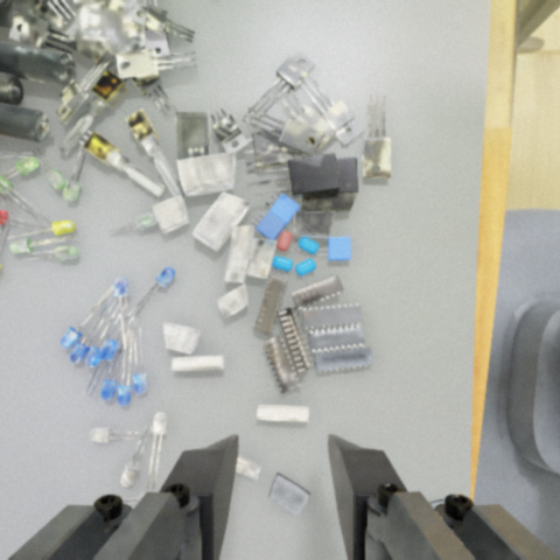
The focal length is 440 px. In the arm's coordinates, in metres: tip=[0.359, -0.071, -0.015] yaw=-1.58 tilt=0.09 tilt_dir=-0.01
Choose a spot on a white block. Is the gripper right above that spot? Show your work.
White block: at (289, 415)
Where the gripper would land: (282, 420)
Error right in the image ≈ 0.003 m
Error up in the image ≈ 0.001 m
Image right, in the arm's axes = (cos(yaw), sin(yaw)) = (cos(-1.58), sin(-1.58)) = (-0.009, -1.000)
Image up, in the arm's axes = (-sin(yaw), cos(yaw)) = (1.000, -0.009)
Move = error right · image right + error up · image up = 0.003 · (-0.009, -1.000) + 0.001 · (1.000, -0.009) = (0.001, -0.003) m
Goal = tip + move = (0.359, -0.071) + (0.001, -0.003) = (0.360, -0.074) m
Length of the move = √(0.001² + (-0.003)²) = 0.003 m
Lined up (within 0.02 m)? 0.003 < 0.02, so yes
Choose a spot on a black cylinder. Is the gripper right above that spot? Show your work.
Black cylinder: at (25, 127)
Where the gripper would land: (282, 420)
Error right in the image ≈ -0.111 m
Error up in the image ≈ 0.123 m
Image right, in the arm's axes = (cos(yaw), sin(yaw)) = (cos(-1.58), sin(-1.58)) = (-0.009, -1.000)
Image up, in the arm's axes = (-sin(yaw), cos(yaw)) = (1.000, -0.009)
Move = error right · image right + error up · image up = -0.111 · (-0.009, -1.000) + 0.123 · (1.000, -0.009) = (0.124, 0.110) m
Goal = tip + move = (0.359, -0.071) + (0.124, 0.110) = (0.483, 0.039) m
Length of the move = √(0.124² + 0.110²) = 0.166 m
Lined up (within 0.02 m)? 0.166 ≥ 0.02, so no
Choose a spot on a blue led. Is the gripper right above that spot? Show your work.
Blue led: at (168, 273)
Where the gripper would land: (282, 420)
Error right in the image ≈ -0.050 m
Error up in the image ≈ 0.062 m
Image right, in the arm's axes = (cos(yaw), sin(yaw)) = (cos(-1.58), sin(-1.58)) = (-0.009, -1.000)
Image up, in the arm's axes = (-sin(yaw), cos(yaw)) = (1.000, -0.009)
Move = error right · image right + error up · image up = -0.050 · (-0.009, -1.000) + 0.062 · (1.000, -0.009) = (0.062, 0.049) m
Goal = tip + move = (0.359, -0.071) + (0.062, 0.049) = (0.421, -0.022) m
Length of the move = √(0.062² + 0.049²) = 0.079 m
Lined up (within 0.02 m)? 0.079 ≥ 0.02, so no
